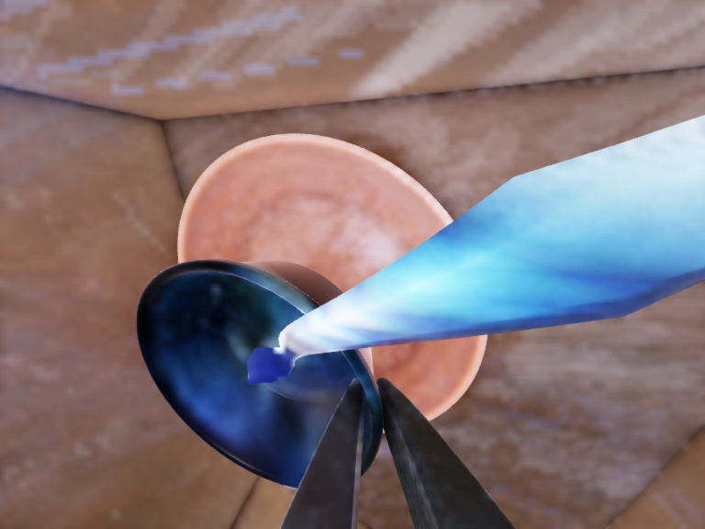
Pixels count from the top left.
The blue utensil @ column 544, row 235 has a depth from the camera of 2.2 cm.
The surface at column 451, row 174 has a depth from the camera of 10.7 cm.
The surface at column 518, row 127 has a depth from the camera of 9.3 cm.
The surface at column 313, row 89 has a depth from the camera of 9.4 cm.
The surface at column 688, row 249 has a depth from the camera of 1.7 cm.
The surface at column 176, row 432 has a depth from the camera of 18.3 cm.
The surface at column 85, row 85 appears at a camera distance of 9.1 cm.
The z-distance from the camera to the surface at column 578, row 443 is 13.7 cm.
